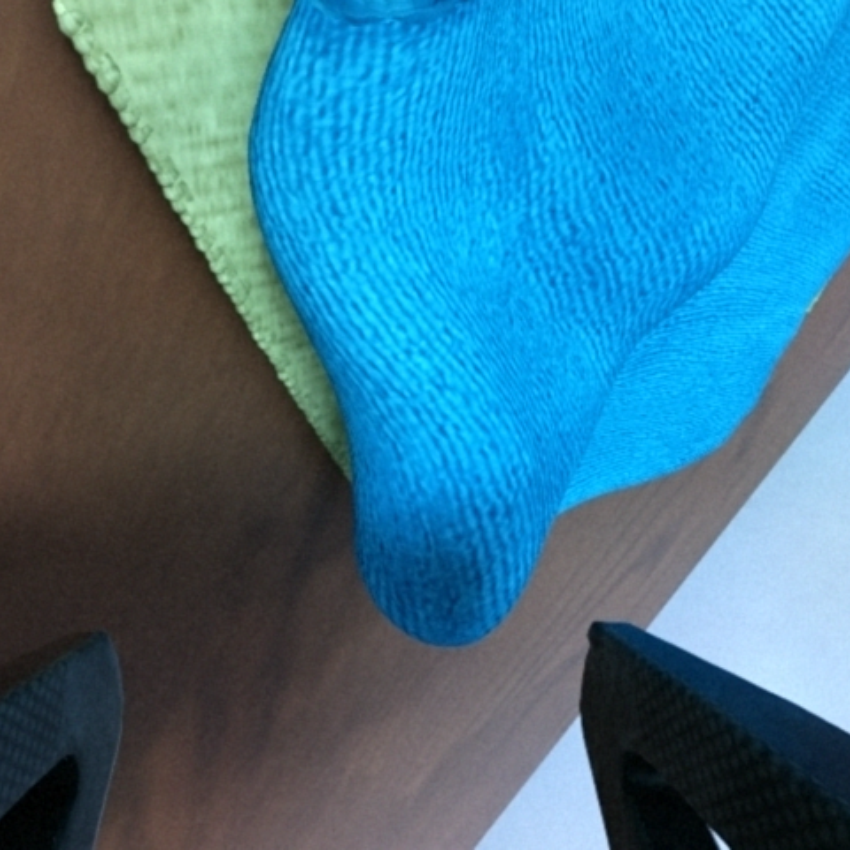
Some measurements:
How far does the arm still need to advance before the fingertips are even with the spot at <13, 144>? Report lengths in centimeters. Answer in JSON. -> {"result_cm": 4.2}
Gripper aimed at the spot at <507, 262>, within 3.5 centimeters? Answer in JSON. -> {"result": false}
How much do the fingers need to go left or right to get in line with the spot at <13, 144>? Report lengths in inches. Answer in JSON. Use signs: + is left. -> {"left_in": 2.0}
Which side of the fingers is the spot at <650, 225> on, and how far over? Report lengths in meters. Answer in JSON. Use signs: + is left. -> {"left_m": -0.051}
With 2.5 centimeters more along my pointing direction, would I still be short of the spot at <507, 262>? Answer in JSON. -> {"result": true}
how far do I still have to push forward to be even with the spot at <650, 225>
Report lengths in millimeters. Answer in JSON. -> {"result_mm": 53}
